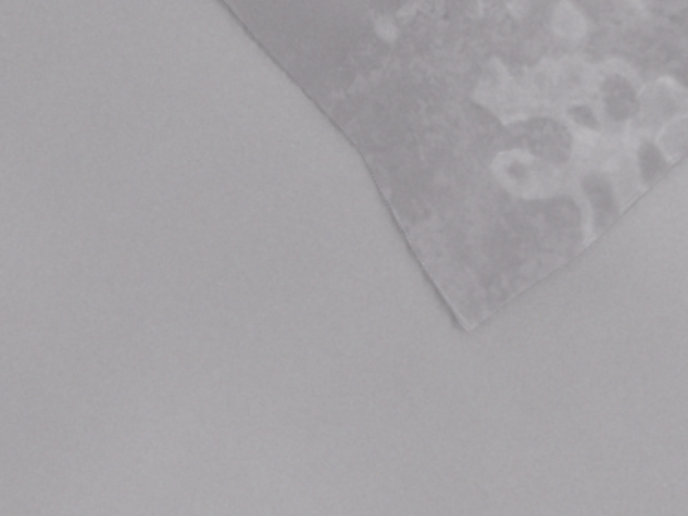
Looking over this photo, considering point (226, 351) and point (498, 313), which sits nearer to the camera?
point (498, 313)

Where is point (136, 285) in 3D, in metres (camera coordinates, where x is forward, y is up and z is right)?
(0.217, -0.008, -0.076)

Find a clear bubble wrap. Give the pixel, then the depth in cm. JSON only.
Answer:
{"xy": [510, 6], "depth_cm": 17.1}

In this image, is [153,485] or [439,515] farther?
[153,485]

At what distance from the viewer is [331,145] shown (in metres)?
0.195

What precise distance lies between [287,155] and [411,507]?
150 mm

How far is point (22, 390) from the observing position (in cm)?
22.9

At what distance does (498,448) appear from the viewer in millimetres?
193

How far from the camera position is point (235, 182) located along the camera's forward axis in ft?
0.672

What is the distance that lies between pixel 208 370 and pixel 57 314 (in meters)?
0.063

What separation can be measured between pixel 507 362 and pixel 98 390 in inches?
6.39

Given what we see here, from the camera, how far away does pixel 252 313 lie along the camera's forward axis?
0.208 m

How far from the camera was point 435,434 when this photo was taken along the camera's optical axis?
198 mm

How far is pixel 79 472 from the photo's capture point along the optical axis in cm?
22.7

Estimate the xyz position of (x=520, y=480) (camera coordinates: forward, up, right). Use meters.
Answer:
(0.192, -0.088, 0.074)

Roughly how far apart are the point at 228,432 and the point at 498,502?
0.111 m

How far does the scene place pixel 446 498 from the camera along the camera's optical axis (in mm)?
199

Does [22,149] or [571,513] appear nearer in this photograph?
[571,513]
